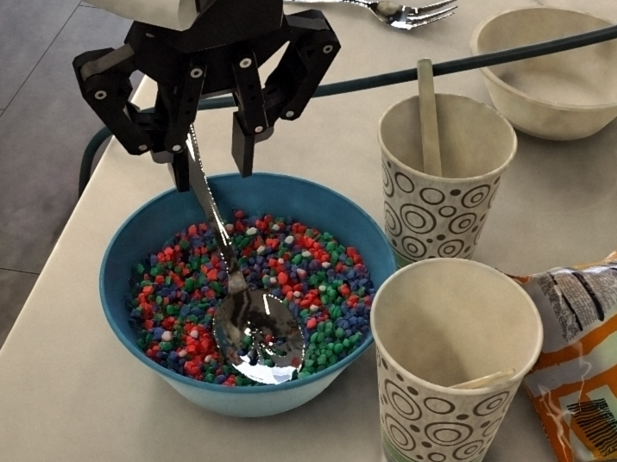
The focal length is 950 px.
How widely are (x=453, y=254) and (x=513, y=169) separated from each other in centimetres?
15.6

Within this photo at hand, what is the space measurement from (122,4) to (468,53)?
553mm

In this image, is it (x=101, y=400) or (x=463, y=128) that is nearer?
(x=101, y=400)

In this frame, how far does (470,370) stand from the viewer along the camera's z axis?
557 millimetres

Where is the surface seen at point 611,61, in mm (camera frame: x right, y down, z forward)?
(262, -146, 810)

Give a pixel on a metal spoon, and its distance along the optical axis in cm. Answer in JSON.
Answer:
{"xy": [244, 309], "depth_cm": 59.0}

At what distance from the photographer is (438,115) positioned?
2.077 feet

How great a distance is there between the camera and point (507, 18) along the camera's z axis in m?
0.814

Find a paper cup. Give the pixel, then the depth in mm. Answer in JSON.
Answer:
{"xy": [414, 333], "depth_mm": 545}

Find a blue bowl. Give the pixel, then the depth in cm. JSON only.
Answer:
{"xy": [155, 221], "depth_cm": 61.4}

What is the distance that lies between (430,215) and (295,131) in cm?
21.4

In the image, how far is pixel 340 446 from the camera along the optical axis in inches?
22.21

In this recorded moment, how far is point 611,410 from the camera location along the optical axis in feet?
1.813

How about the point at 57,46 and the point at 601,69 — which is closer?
the point at 601,69

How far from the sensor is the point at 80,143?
2.100 m

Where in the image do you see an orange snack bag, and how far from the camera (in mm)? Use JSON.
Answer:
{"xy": [581, 358], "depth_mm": 560}

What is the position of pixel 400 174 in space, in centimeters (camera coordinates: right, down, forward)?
(5.6, -3.4, 58.0)

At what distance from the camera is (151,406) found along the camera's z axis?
0.580m

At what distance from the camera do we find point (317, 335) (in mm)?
555

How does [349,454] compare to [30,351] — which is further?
[30,351]

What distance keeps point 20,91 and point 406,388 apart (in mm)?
1933
